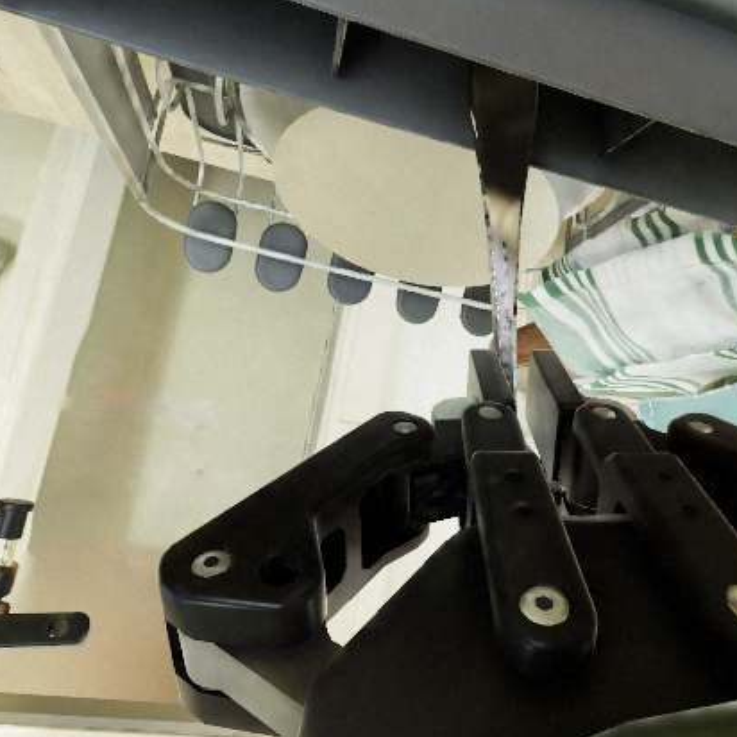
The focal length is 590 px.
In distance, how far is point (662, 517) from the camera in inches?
3.32

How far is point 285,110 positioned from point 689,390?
1.123 ft

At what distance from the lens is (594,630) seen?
0.068 metres

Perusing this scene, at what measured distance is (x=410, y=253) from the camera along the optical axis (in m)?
0.372

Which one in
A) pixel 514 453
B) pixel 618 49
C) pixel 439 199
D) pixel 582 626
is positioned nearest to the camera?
pixel 582 626

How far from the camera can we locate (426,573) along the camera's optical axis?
3.38 inches

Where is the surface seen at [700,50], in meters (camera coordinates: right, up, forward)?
(0.093, 0.089, 0.156)

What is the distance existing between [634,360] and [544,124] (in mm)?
252

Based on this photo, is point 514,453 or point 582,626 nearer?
point 582,626

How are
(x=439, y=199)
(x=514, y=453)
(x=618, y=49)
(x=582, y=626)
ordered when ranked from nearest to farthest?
(x=582, y=626), (x=514, y=453), (x=618, y=49), (x=439, y=199)

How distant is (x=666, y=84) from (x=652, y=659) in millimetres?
146

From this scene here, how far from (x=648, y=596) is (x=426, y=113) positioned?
16.5 centimetres

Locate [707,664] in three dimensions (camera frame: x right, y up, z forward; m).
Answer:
(0.041, -0.035, 0.069)

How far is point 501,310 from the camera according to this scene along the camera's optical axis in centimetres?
17.4

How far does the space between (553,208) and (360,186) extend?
104 mm

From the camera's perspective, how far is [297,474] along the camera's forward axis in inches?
4.10

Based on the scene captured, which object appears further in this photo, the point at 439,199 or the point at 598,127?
the point at 439,199

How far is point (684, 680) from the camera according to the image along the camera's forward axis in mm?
67

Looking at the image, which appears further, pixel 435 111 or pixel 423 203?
pixel 423 203

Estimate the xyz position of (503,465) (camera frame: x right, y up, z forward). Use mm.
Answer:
(23, -16, 98)

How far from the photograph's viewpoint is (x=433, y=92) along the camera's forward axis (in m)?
0.195

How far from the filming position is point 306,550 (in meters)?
0.087
